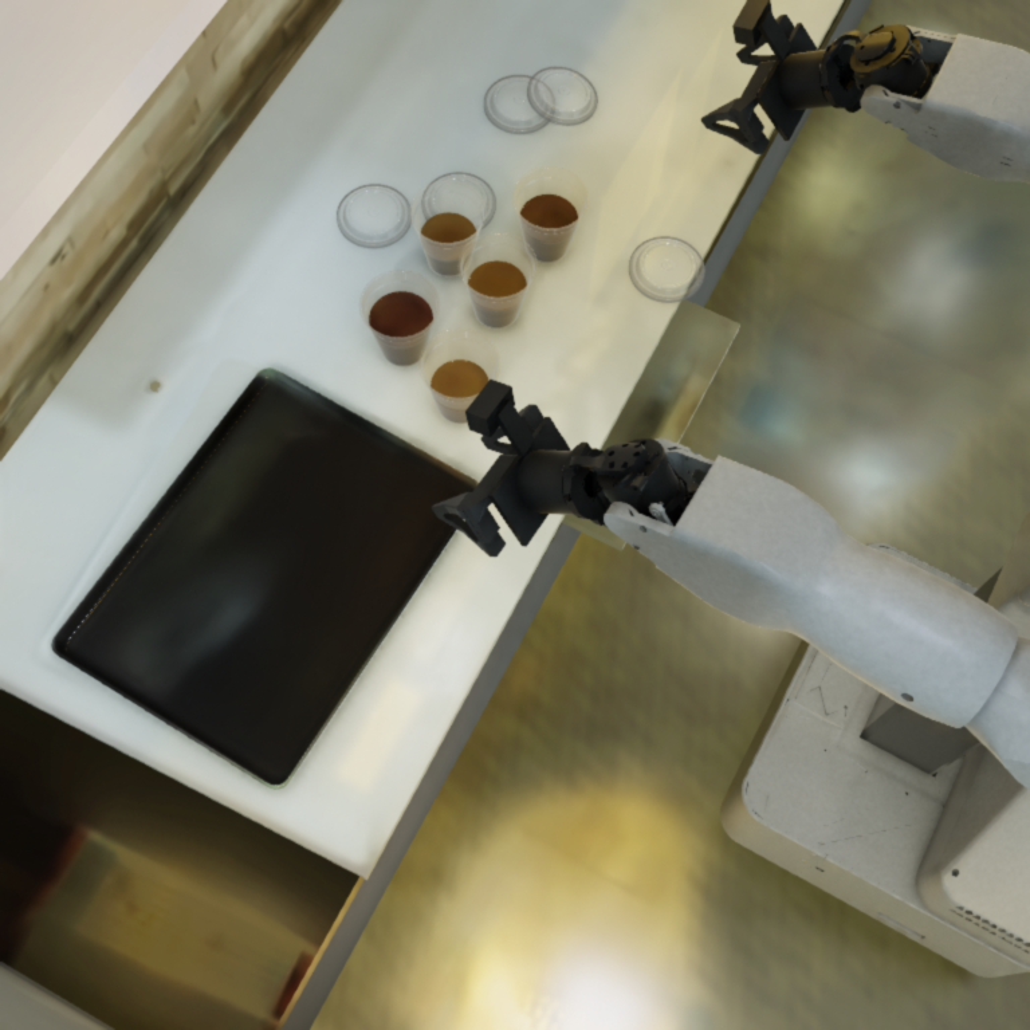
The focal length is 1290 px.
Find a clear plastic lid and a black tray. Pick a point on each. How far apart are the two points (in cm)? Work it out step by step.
Clear plastic lid: pixel (655, 274), depth ≈ 158.6 cm
Black tray: pixel (287, 504), depth ≈ 146.4 cm
Gap across the image ≈ 51.5 cm
Depth gap = 158.6 − 146.4 = 12.2 cm
Total distance = √(gap across the image² + depth gap²) = √(51.5² + 12.2²) = 52.9 cm
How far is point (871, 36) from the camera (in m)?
1.269
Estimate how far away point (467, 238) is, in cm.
155.7
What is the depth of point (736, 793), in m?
1.938
